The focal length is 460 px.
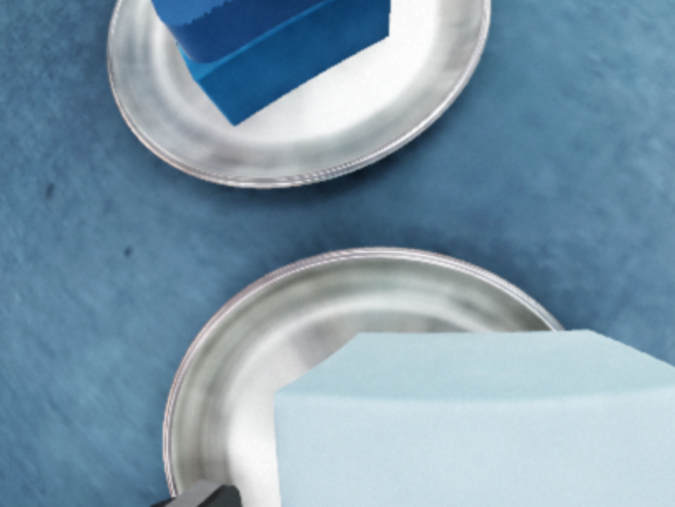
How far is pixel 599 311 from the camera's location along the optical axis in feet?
0.439

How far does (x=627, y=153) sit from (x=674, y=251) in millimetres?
40

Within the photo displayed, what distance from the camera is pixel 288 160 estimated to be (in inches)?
5.65

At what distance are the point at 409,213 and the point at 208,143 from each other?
2.77 inches

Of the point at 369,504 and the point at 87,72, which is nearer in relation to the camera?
the point at 369,504

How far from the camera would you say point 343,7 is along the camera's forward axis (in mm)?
116

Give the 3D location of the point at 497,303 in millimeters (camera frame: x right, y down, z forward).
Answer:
(47, 15, 130)

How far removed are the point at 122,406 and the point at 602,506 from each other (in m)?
0.148

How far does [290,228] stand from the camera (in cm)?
14.6

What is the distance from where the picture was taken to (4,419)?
0.153m

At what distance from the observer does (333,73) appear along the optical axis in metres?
0.147

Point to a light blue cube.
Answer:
(521, 456)

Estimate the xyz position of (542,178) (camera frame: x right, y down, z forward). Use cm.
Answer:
(6.7, -2.4, 13.9)

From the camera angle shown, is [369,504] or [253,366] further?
[253,366]

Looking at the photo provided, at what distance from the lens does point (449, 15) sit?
0.472 ft

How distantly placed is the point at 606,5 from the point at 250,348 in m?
0.184

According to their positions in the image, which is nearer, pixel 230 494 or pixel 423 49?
pixel 230 494

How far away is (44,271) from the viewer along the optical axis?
155mm
